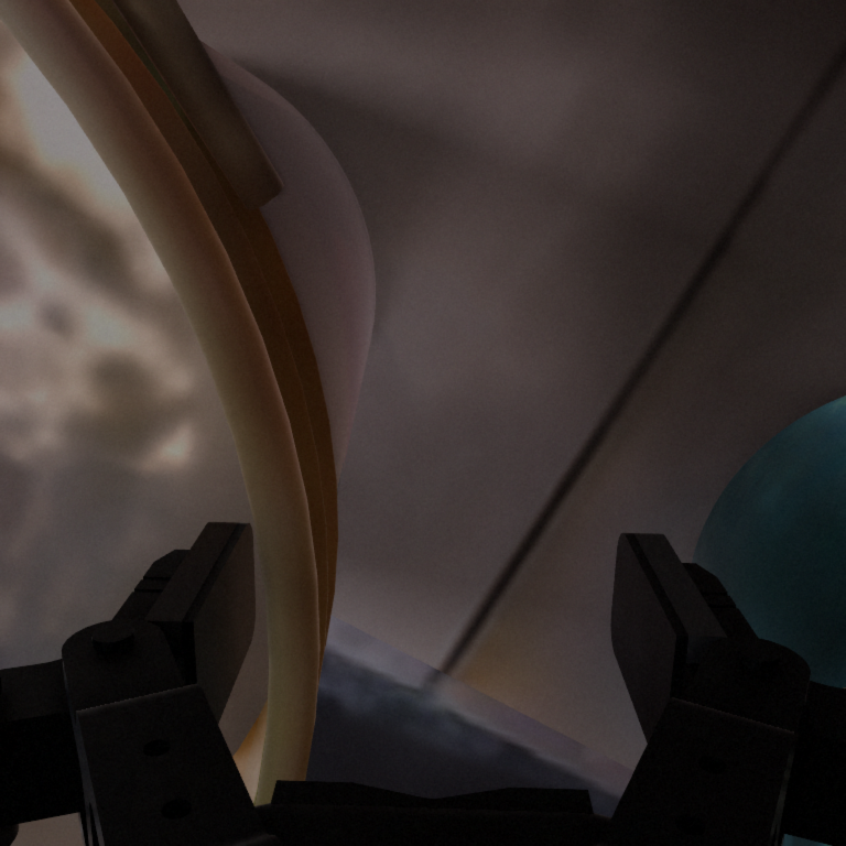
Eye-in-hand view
Which way to the point at (294, 249) from the tool tip, left or right?
A: left
B: right
A
What side-to-side motion aligns the claw with the point at (89, 470)?
A: left: 79 millimetres
B: right: 79 millimetres
A
Across and up/down, how far is the point at (812, 614) from where the TCP is pointing?
A: right: 154 millimetres / down: 109 millimetres
B: left: 154 millimetres / up: 109 millimetres
C: left: 154 millimetres / down: 109 millimetres
D: right: 154 millimetres / up: 109 millimetres
A
How far ahead, along the approach direction, is the point at (812, 614) from the gripper fingers?
A: 290 millimetres
B: 131 millimetres
C: 195 millimetres
D: 88 millimetres
C
